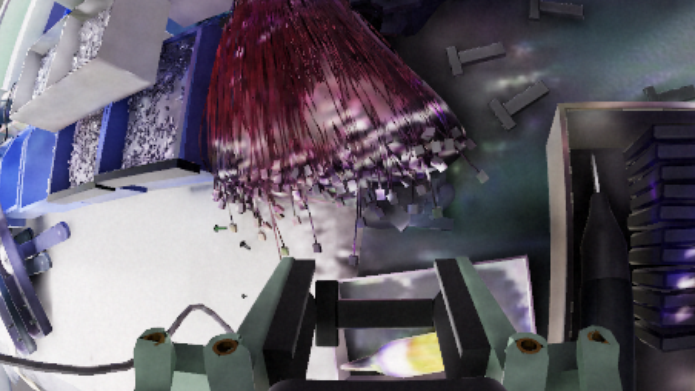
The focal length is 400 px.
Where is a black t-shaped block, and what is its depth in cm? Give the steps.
Location: (397, 310)
Opposite edges: (317, 314), (433, 314)
Apparent span = 433 − 317 = 116 px
True span ≈ 4.2 cm
Depth = focal length × true span / apparent span = 400 × 4.2 / 116 = 14.5 cm
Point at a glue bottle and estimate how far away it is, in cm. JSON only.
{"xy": [412, 359], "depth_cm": 23.7}
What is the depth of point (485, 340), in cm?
9.5
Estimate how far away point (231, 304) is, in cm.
32.1
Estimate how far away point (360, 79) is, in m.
0.24
